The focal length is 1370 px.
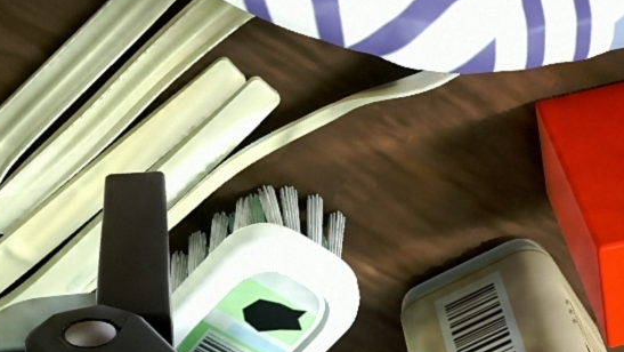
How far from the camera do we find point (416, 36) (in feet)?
0.88

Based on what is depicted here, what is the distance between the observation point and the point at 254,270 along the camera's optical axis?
31.9 cm

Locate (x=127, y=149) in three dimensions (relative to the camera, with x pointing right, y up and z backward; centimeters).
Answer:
(-4.4, 0.6, -32.6)

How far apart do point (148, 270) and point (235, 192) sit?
0.671 feet

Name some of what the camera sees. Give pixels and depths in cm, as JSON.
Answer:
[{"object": "disposable utensil", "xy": [73, 140], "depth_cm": 32.4}, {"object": "plastic fork", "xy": [329, 113], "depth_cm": 32.0}]

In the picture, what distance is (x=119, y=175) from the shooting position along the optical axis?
161mm

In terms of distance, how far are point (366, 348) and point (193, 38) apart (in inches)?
4.34

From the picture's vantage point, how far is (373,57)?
0.33 m

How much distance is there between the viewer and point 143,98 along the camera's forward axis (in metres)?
0.32

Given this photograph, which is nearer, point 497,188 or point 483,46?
point 483,46

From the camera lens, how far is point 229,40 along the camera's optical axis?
318 millimetres

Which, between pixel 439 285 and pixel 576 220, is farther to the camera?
pixel 439 285

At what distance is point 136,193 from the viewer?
0.16 metres

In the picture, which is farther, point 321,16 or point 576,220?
point 576,220

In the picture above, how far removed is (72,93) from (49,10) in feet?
0.07

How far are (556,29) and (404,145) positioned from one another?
0.244 ft

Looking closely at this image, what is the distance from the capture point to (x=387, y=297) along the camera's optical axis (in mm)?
367

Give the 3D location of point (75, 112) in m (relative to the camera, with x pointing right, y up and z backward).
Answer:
(-0.056, 0.015, -0.323)
